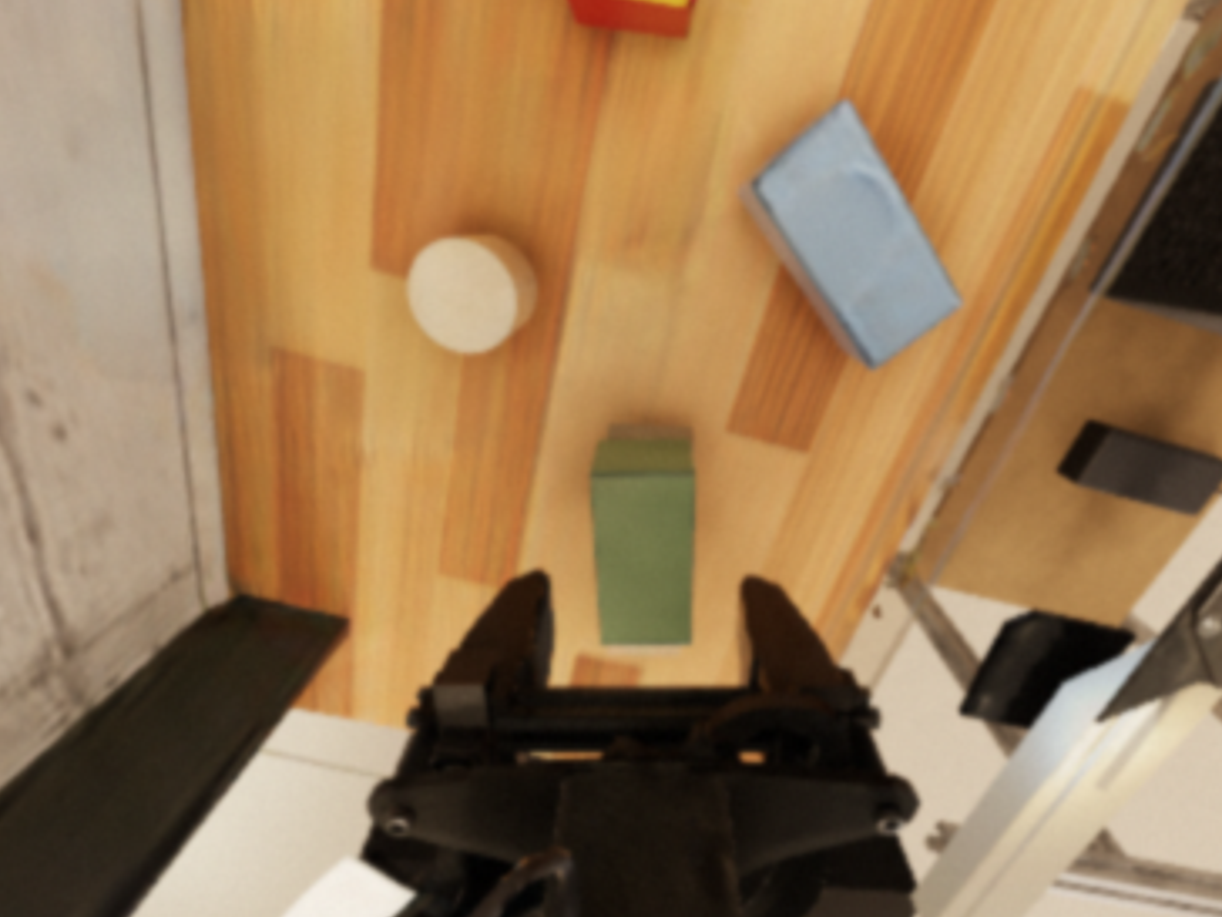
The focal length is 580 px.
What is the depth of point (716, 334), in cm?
18.6
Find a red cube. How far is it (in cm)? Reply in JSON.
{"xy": [616, 8], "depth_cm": 13.5}
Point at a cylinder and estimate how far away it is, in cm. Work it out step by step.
Position in the image: (448, 300)
Endpoints: (409, 293), (536, 293)
Span in pixels = 536 − 409 = 127 px
True span ≈ 3.4 cm
Distance = focal length × true span / span in pixels = 580 × 3.4 / 127 = 15.5 cm
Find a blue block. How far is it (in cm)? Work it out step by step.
Position in the image: (847, 223)
Endpoints: (789, 140), (919, 336)
Span in pixels = √((919 − 789)² + (336 − 140)²) = 235 px
True span ≈ 5.9 cm
Distance = focal length × true span / span in pixels = 580 × 5.9 / 235 = 14.6 cm
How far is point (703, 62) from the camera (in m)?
0.155
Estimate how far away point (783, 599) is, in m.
0.153
